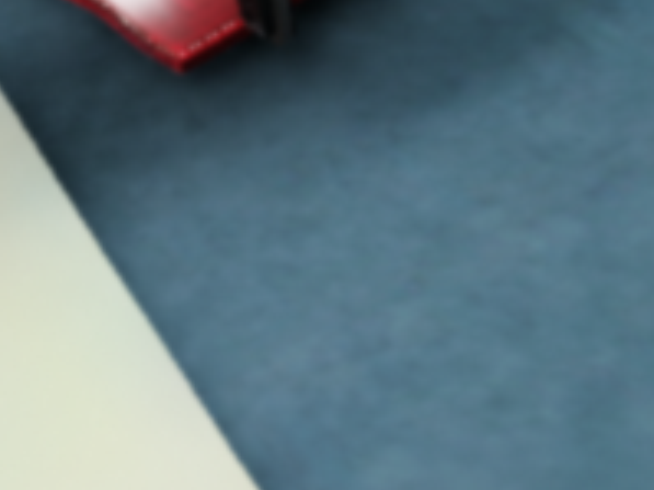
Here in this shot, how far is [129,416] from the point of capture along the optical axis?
0.526 m

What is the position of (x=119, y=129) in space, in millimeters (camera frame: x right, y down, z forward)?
(-82, -46, 627)

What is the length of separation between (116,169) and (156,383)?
111 millimetres

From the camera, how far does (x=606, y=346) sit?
1.748 ft

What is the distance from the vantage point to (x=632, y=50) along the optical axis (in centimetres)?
62.9

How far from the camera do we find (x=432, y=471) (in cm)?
50.7

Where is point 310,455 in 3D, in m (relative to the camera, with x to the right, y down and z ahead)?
(-0.005, 0.067, 0.515)

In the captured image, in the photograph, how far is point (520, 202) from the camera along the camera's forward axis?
22.84 inches

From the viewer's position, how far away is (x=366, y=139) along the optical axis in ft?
2.000

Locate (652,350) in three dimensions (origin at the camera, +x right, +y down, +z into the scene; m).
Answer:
(0.107, 0.034, 0.530)

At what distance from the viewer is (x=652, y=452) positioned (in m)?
0.504

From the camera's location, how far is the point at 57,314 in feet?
1.826

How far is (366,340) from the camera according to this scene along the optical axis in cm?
54.4
